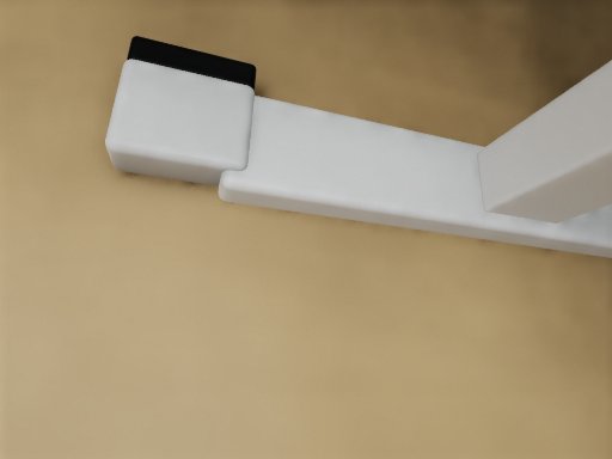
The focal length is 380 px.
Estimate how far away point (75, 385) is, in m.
0.199
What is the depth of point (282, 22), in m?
0.315
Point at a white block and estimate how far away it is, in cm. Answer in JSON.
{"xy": [204, 138], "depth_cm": 22.6}
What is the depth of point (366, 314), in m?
0.259
